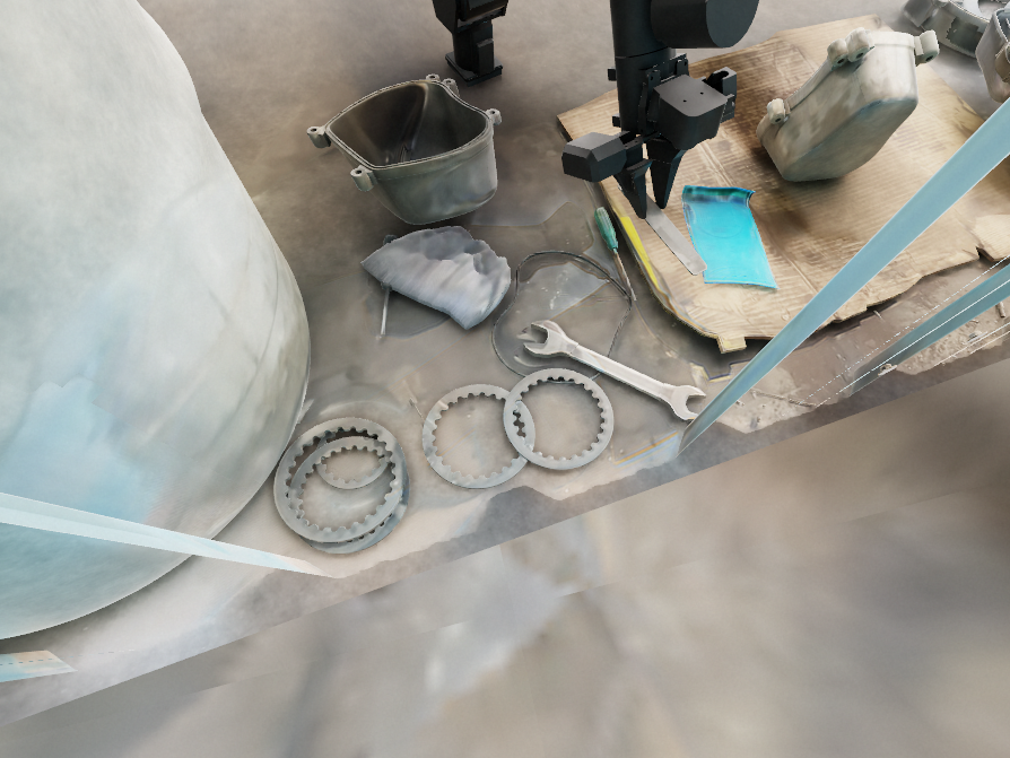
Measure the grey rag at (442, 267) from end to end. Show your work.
Actual span ≈ 14.1 cm
Endpoints: (397, 239), (498, 303)
Span in pixels = √((498 − 397)² + (303 − 239)²) = 120 px
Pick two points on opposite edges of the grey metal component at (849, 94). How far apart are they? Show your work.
Actual span ≈ 12.2 cm
Endpoints: (820, 65), (890, 136)
Span in pixels = √((890 − 820)² + (136 − 65)²) = 100 px
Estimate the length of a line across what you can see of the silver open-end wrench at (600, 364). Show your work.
Actual span ≈ 17.0 cm
Endpoints: (545, 340), (685, 402)
Span in pixels = √((685 − 545)² + (402 − 340)²) = 153 px
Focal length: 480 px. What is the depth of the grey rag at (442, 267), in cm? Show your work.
Distance = focal length × actual span ÷ span in pixels = 480 × 14.1 ÷ 120 = 56.4 cm
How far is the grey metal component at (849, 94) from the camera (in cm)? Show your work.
Distance = focal length × actual span ÷ span in pixels = 480 × 12.2 ÷ 100 = 58.6 cm
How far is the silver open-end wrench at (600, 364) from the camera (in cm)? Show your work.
Distance = focal length × actual span ÷ span in pixels = 480 × 17.0 ÷ 153 = 53.3 cm
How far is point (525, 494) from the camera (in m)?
0.484
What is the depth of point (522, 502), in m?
0.481
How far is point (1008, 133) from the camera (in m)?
0.173
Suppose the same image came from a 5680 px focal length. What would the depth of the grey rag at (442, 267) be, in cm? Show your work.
Distance = focal length × actual span ÷ span in pixels = 5680 × 14.1 ÷ 120 = 667.4 cm
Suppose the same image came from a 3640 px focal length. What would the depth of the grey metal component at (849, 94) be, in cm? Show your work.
Distance = focal length × actual span ÷ span in pixels = 3640 × 12.2 ÷ 100 = 444.1 cm
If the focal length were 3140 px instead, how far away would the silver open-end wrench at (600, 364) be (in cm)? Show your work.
Distance = focal length × actual span ÷ span in pixels = 3140 × 17.0 ÷ 153 = 348.9 cm
